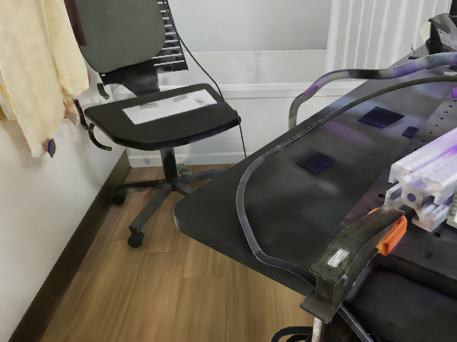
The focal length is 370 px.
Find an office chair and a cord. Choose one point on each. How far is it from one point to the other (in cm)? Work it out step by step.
Office chair: at (117, 45), depth ≈ 132.2 cm
Cord: at (244, 222), depth ≈ 26.8 cm
Gap across the image ≈ 74.9 cm
Depth gap = 132.2 − 26.8 = 105.4 cm
Distance = √(gap across the image² + depth gap²) = √(74.9² + 105.4²) = 129.3 cm
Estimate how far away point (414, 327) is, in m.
0.213
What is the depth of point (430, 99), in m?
0.548
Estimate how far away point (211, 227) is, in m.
0.291
